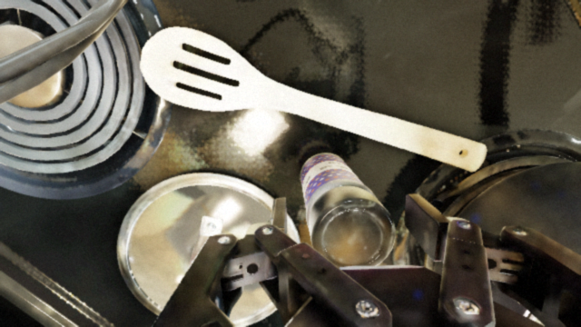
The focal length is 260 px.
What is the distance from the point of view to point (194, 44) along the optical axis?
203 millimetres

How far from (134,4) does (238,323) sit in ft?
1.012

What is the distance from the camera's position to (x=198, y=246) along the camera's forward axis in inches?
8.63

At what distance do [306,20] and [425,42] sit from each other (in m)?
0.100

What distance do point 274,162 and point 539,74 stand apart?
0.242 metres

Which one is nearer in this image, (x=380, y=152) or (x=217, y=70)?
(x=217, y=70)

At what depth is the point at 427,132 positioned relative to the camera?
0.221 m

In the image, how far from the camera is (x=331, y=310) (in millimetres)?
69

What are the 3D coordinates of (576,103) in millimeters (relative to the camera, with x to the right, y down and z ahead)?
(254, -54, 227)

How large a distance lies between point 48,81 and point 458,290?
11.63 inches

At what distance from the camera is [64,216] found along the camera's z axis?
247 mm

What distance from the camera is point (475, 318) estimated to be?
6.2 centimetres

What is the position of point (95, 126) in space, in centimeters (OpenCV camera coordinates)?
(-16.5, -3.1, 21.6)

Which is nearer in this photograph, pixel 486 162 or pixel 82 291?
pixel 486 162

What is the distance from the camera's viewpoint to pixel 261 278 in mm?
112

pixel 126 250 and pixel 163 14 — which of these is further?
pixel 126 250

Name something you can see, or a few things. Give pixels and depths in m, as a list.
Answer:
- purple spice jar (326,170): 0.179 m
- slotted wooden spatula (397,129): 0.221 m

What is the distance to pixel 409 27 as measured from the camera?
0.209 metres
